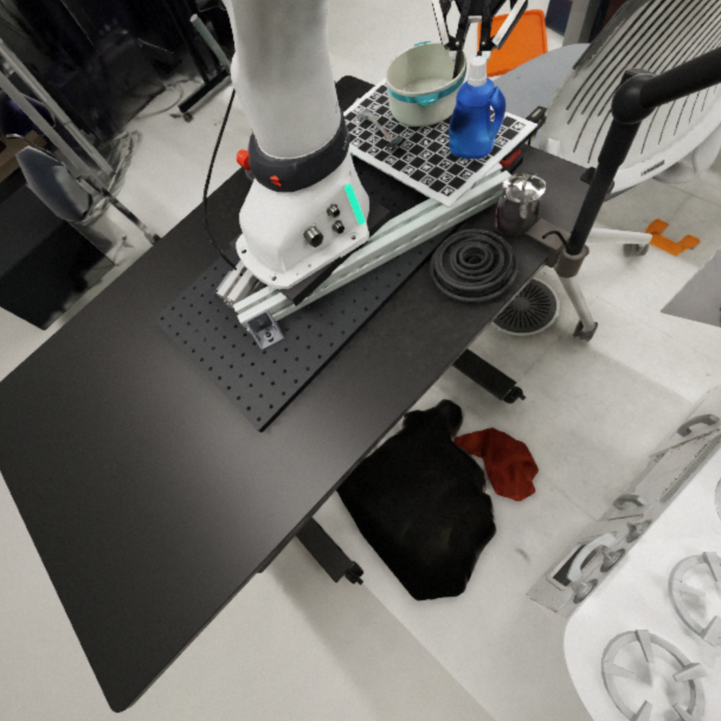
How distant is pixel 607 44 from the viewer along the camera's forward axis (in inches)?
24.99

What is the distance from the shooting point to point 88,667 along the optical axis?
3.797 ft

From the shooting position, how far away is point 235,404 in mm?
579

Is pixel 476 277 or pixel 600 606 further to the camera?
pixel 600 606

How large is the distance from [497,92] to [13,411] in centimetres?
92.4

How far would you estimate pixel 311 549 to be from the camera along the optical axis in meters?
1.109

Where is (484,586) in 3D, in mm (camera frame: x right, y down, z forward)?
(344, 633, 1084)

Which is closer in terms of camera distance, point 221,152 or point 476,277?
point 476,277

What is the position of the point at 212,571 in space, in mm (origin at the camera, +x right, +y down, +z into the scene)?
(-196, 278, 495)

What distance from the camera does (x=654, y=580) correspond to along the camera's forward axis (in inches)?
25.99

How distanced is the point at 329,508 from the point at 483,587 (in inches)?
19.57

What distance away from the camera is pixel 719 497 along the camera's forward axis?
69.7 cm

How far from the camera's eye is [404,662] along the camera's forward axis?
103.7 cm

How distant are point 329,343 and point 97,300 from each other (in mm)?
495

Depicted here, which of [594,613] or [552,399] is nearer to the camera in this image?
[594,613]

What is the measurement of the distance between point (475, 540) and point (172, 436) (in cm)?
87.1

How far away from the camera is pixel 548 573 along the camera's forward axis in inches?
38.32
